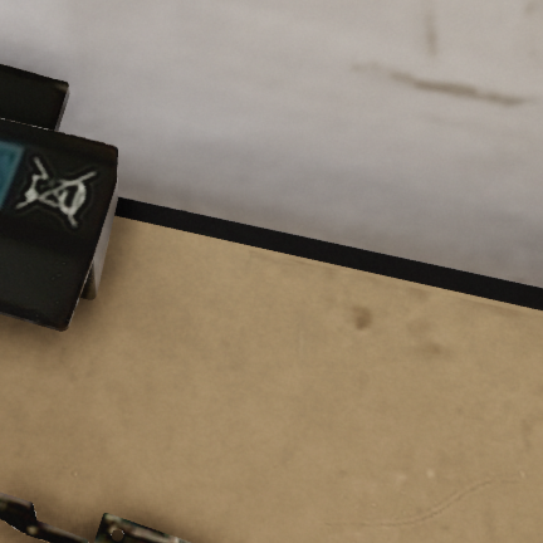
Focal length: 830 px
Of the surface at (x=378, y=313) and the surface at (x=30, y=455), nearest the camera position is the surface at (x=30, y=455).
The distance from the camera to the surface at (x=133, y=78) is 7.7 inches.
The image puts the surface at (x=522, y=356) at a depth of 7.6 inches.
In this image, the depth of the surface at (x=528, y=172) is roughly 8.0 inches.
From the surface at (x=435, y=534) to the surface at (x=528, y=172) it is 3.3 inches.
